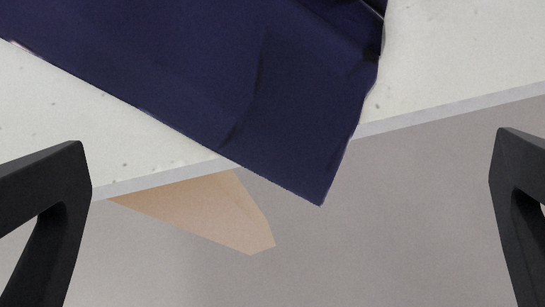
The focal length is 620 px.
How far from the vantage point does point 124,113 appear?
0.899ft

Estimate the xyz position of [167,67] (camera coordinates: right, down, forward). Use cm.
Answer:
(-4.6, -3.8, 27.5)

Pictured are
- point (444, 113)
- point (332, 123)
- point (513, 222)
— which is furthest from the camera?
point (444, 113)

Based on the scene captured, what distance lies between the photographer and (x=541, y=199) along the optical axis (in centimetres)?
10.7

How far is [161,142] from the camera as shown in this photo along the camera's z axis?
0.27 m

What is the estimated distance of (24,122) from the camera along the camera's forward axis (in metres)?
0.28

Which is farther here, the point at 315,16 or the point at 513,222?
the point at 315,16

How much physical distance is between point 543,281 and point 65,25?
0.775ft

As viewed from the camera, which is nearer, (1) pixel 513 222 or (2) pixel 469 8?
(1) pixel 513 222

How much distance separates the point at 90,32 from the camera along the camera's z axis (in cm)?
28.1

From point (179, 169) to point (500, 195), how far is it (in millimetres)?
169

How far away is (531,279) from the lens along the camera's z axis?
0.11 m

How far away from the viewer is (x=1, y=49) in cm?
28.3

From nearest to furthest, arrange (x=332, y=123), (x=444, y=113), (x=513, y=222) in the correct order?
(x=513, y=222), (x=332, y=123), (x=444, y=113)

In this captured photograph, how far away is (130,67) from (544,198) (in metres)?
0.21

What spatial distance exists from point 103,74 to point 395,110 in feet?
0.42

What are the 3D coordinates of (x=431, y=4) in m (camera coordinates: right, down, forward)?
(0.072, -0.068, 0.276)

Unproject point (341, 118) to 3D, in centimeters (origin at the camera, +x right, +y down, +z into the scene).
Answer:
(3.0, -1.5, 26.6)

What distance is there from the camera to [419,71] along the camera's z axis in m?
0.27

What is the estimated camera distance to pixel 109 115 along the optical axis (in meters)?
0.27

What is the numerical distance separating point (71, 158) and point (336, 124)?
15.3cm

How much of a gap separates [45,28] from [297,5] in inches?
4.48
